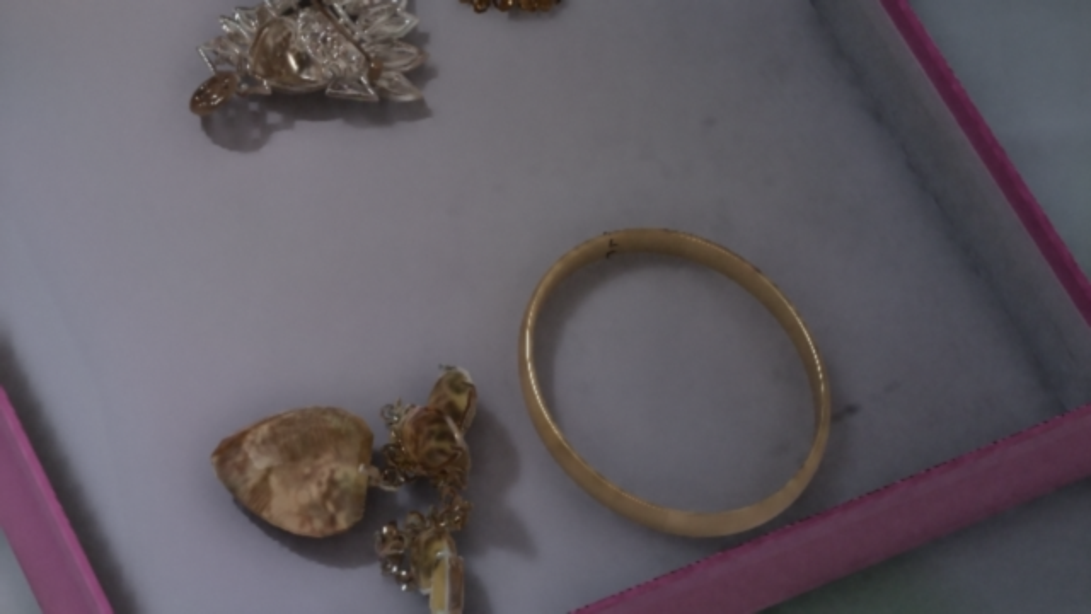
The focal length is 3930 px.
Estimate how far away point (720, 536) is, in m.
0.716
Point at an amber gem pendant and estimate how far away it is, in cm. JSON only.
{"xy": [302, 471], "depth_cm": 69.9}
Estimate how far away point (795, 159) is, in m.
0.762
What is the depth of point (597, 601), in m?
0.674
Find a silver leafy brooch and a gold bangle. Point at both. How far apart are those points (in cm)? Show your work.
Silver leafy brooch: pixel (300, 38), depth ~ 75.6 cm
Gold bangle: pixel (696, 521), depth ~ 71.0 cm
Gap across the image ~ 11.7 cm
Depth gap = 75.6 - 71.0 = 4.6 cm
Distance = sqrt(gap across the image**2 + depth gap**2) = sqrt(11.7**2 + 4.6**2) = 12.6 cm
